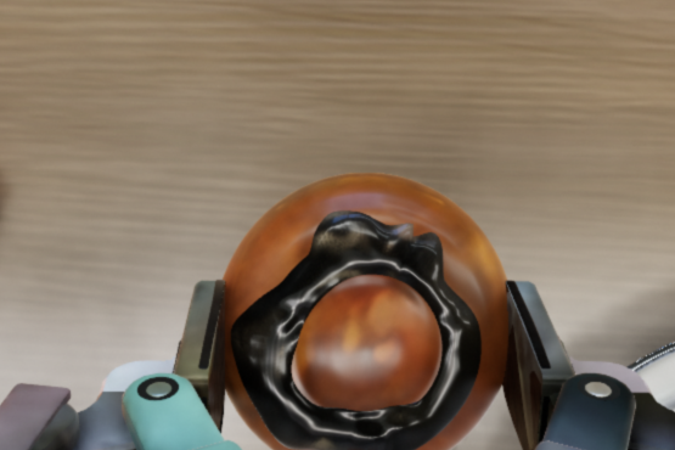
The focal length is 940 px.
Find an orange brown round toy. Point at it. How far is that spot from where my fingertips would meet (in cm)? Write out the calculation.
Where the fingertips would meet: pixel (361, 312), depth ≈ 20.5 cm
Orange brown round toy: pixel (384, 293), depth ≈ 18.4 cm
Forward = object depth - fingertip depth = 18.4 - 20.5 = -2.1 cm
Right of the fingertips ≈ 0.3 cm
Down from the fingertips ≈ -0.7 cm
Distance = √(forward² + right² + down²) = √((-2.1)² + 0.3² + (-0.7)²) = 2.2 cm
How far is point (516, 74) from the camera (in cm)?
27.0
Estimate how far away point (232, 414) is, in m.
0.282
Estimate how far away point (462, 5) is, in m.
0.269
